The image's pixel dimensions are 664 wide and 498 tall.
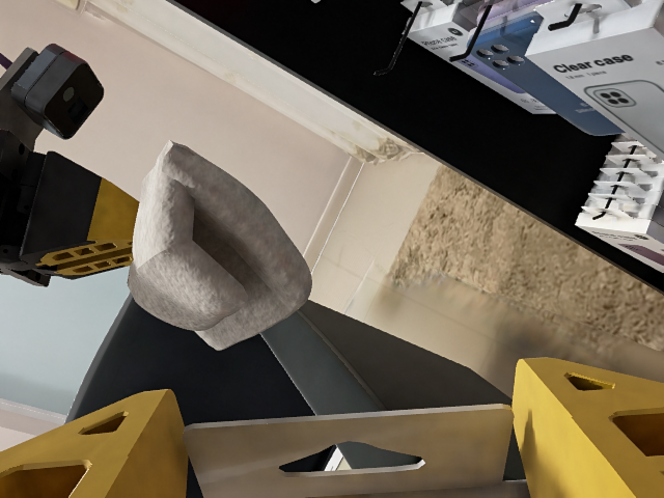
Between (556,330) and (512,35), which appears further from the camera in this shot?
(556,330)

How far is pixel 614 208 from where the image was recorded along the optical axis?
632mm

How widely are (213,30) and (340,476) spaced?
6.125 ft

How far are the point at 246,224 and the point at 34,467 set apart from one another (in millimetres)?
166

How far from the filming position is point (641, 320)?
112.6 cm

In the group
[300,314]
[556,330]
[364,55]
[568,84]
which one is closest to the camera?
[568,84]

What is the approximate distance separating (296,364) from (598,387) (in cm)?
77.8

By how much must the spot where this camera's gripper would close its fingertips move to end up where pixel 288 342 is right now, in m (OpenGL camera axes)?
(-0.067, -0.118, -0.793)

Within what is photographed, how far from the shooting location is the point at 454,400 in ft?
2.755

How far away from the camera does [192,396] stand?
984mm

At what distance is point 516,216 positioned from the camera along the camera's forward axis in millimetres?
1543

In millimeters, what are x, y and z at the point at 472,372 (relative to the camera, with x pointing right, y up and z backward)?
(284, -250, -1195)

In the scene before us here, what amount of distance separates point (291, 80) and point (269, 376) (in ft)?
3.992

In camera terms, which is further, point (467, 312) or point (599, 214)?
point (467, 312)

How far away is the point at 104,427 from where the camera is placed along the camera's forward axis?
0.264 feet

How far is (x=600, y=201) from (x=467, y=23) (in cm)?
28.0

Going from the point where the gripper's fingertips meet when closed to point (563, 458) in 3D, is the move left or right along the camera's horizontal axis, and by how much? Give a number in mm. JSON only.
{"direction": "right", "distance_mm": 26}

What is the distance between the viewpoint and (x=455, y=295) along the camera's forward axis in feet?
5.401

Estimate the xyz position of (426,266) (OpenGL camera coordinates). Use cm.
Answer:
(28.9, -5.2, -179.9)

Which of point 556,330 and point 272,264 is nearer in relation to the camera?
point 272,264

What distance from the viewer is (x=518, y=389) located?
9.3cm

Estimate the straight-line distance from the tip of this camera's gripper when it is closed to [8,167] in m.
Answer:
0.289

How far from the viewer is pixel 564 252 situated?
135.3cm

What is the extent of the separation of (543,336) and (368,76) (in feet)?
3.127

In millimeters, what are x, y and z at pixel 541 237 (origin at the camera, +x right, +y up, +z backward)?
(507, 29, -1436)

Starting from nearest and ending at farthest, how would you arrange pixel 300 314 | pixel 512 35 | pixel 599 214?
1. pixel 512 35
2. pixel 599 214
3. pixel 300 314

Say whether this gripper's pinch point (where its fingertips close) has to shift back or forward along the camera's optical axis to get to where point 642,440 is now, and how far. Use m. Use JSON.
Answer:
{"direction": "back", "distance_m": 0.021}
